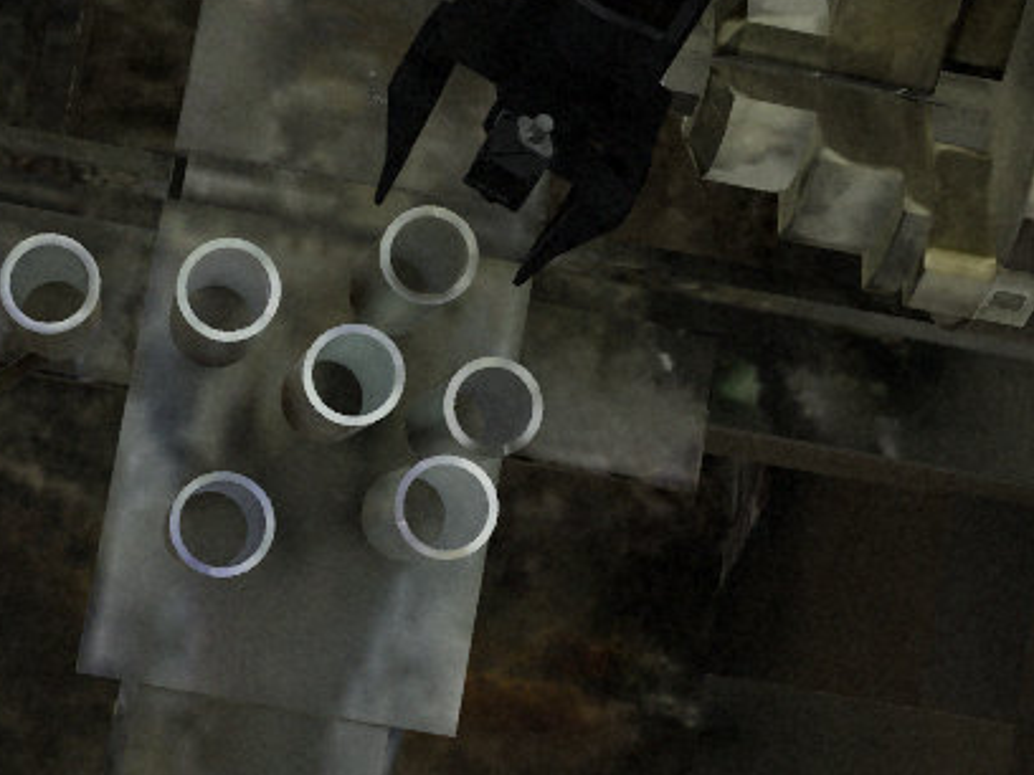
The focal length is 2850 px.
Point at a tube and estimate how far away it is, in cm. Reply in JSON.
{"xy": [409, 231], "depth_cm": 131.6}
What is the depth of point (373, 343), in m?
1.269
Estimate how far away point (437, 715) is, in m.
1.399
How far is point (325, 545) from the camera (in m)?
1.404
